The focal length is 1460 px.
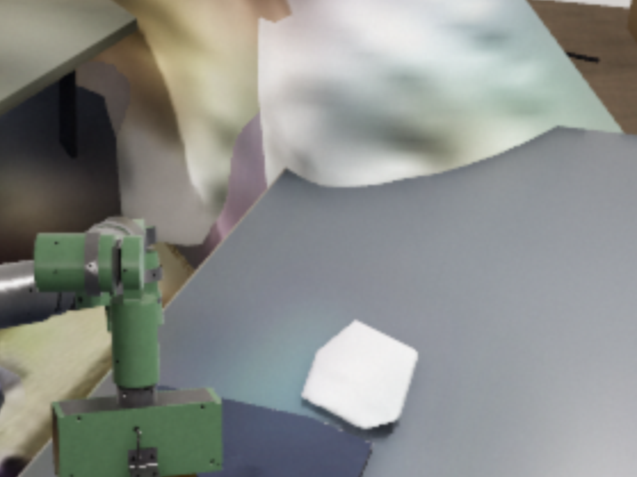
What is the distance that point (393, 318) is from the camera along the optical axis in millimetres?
2181

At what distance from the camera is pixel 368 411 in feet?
6.092

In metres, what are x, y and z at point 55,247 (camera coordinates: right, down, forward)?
(-0.234, 0.008, 1.299)

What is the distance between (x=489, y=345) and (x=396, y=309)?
0.171 metres

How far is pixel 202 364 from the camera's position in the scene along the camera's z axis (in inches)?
78.75

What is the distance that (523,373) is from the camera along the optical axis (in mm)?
2034

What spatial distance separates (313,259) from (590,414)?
61.2 centimetres

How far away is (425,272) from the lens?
7.724 feet

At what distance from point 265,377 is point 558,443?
40.0 centimetres

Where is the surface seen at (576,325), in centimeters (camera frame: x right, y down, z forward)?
(38.5, 13.0, 219.7)

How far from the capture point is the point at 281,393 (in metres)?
1.932

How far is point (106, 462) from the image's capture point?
1335 mm

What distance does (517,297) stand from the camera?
228.1 cm

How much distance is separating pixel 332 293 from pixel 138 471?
944 millimetres

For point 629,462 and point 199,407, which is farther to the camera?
point 629,462
